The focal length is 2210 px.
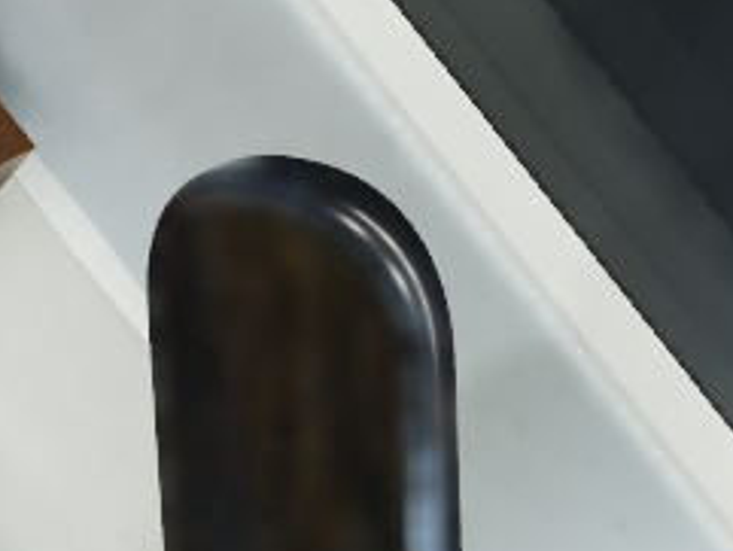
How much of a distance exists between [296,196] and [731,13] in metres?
0.15

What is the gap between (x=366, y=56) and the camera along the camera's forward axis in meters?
0.28

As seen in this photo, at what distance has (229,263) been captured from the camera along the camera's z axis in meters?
0.13

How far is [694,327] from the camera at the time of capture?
276mm

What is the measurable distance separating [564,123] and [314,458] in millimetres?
154

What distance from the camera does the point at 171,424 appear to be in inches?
5.25

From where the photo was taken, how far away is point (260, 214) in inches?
4.85

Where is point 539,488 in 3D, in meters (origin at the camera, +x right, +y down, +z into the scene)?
(0.022, 0.027, 0.281)

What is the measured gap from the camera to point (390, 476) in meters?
0.12

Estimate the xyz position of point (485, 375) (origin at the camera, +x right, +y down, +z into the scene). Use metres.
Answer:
(0.015, 0.013, 0.280)

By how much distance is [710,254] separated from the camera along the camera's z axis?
0.889 ft

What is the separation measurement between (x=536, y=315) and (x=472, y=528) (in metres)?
0.03

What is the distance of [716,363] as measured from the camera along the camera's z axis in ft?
0.91

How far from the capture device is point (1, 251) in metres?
0.30

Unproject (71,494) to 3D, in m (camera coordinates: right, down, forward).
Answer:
(-0.038, 0.028, 0.285)
